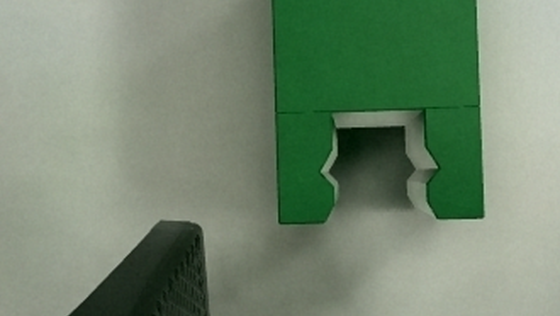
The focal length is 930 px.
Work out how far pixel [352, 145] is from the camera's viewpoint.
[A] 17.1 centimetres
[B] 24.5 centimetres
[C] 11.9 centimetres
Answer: A
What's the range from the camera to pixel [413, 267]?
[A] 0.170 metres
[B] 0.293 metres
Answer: A
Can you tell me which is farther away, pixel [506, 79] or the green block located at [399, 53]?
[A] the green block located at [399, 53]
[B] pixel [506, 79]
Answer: B
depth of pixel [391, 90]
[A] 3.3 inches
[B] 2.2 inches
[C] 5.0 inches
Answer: C
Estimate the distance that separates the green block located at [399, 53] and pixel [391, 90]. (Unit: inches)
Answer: 0.2 inches
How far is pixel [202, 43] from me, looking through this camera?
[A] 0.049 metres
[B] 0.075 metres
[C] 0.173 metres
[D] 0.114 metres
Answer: C
